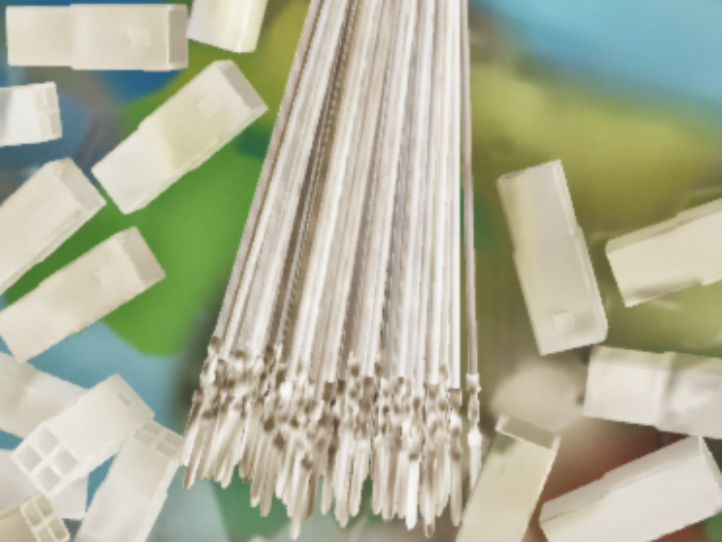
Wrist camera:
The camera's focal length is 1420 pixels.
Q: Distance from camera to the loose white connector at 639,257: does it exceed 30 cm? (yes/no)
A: no
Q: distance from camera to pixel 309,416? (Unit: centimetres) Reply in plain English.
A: I'd say 20.7 cm.
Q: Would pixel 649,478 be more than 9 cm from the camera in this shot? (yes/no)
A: yes
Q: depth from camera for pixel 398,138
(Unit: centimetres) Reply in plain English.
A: It's roughly 20.1 cm from the lens.
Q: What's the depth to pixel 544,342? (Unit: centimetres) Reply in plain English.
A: 20.6 cm.
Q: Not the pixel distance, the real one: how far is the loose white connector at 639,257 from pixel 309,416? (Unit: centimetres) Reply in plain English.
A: I get 5.2 cm.
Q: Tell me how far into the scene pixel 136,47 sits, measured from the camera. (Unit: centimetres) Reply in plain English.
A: Its depth is about 21.1 cm.
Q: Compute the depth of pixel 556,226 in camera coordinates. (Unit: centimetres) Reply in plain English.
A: 20.3 cm from the camera.
